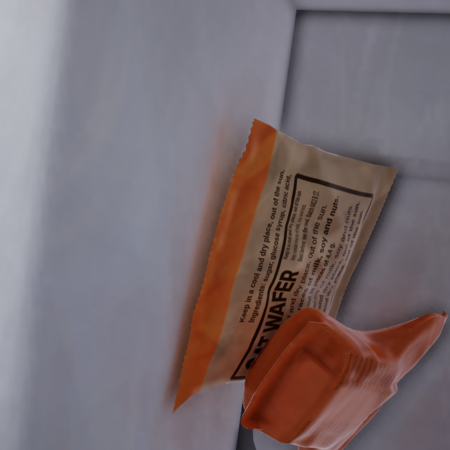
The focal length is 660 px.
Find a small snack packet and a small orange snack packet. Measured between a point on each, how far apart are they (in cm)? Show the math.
Small snack packet: pixel (268, 265), depth ≈ 18.7 cm
Small orange snack packet: pixel (291, 398), depth ≈ 17.7 cm
Offset across the image ≈ 3.5 cm
Depth offset = 18.7 - 17.7 = 1.0 cm
Straight-line distance = √(offset across the image² + depth offset²) = √(3.5² + 1.0²) = 3.6 cm
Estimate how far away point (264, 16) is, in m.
0.205
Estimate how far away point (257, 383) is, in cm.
18.7
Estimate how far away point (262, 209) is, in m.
0.185
